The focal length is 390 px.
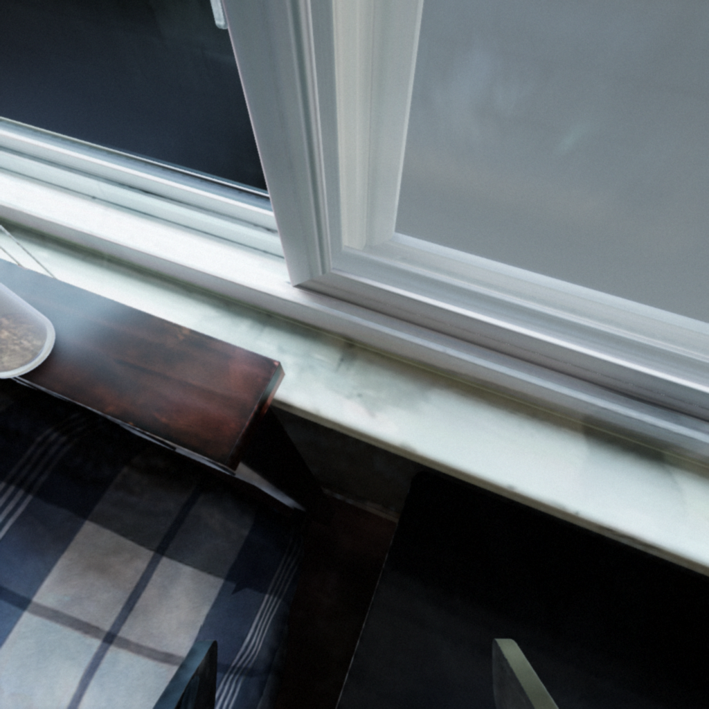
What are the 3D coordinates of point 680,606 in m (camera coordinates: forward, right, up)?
(0.379, 0.315, -0.244)

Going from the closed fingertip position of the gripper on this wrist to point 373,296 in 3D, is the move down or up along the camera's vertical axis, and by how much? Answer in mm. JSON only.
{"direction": "up", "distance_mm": 138}

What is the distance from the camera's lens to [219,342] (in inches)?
9.11

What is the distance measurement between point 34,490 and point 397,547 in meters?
0.38

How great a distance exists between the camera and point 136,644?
37.9cm

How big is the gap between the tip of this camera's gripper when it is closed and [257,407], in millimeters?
120

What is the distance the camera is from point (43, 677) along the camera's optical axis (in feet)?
1.14

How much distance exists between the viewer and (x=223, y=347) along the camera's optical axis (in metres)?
0.23

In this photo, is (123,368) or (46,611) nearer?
(123,368)

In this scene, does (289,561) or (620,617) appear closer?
(620,617)

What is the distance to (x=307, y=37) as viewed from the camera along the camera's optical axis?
5.48 inches

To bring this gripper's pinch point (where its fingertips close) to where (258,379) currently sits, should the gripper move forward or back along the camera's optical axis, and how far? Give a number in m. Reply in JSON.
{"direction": "forward", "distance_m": 0.086}

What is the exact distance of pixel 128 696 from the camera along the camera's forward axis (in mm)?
368

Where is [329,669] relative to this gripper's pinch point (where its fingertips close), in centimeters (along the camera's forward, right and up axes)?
(77.0, -5.7, -62.7)

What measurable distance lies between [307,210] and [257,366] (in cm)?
9.1

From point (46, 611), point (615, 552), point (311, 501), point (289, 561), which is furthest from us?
point (311, 501)

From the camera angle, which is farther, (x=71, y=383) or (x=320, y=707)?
(x=320, y=707)

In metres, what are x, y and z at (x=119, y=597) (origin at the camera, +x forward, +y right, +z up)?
(0.382, -0.229, -0.237)

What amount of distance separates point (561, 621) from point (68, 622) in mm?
464

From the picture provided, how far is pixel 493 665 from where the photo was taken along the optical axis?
120mm

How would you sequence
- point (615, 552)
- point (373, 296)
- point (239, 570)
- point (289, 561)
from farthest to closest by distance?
point (289, 561), point (239, 570), point (615, 552), point (373, 296)

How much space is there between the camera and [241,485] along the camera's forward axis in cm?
108.4

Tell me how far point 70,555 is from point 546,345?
46.2 cm

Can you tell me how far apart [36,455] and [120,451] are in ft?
0.26

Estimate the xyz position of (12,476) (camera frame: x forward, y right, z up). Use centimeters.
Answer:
(40.5, -35.3, -12.6)

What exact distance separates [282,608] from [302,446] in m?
0.23

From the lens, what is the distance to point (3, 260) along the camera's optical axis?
259mm
